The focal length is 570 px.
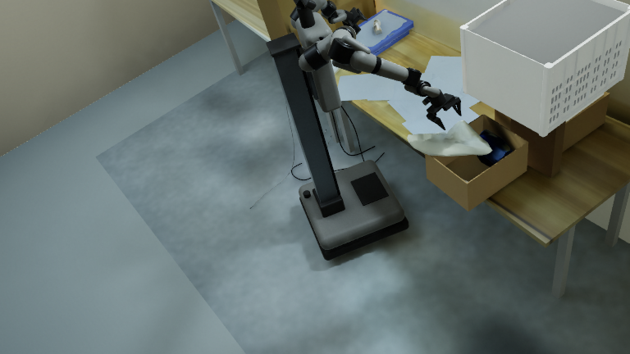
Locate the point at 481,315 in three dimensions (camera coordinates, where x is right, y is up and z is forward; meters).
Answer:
(0.780, -0.649, 2.663)

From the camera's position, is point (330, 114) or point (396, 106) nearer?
point (396, 106)

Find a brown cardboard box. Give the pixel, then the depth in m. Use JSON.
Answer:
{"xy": [503, 172], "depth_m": 2.197}

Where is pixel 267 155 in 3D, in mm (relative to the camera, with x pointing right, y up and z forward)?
(-320, 145, 3784)

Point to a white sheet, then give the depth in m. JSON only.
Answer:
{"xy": [445, 70], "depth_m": 2.846}

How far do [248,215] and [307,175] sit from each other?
1.464 ft

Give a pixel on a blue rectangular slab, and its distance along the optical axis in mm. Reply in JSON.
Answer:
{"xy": [409, 25], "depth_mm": 3111}

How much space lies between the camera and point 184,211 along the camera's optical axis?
141.39 inches

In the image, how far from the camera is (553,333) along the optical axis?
2525 millimetres

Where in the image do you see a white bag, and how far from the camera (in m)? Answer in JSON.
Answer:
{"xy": [427, 142], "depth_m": 2.263}

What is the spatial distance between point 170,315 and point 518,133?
78.97 inches

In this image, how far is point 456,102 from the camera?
213.3cm

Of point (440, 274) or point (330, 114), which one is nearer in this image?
point (440, 274)

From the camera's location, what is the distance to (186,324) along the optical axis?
299.5 cm

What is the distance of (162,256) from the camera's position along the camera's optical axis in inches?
132.47

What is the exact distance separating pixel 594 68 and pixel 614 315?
1180mm

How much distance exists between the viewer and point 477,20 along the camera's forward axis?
2.081 meters

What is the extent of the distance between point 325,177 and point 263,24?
1.253 metres

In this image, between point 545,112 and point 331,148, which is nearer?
point 545,112

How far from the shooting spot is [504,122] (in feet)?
7.768

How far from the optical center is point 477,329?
8.597 ft
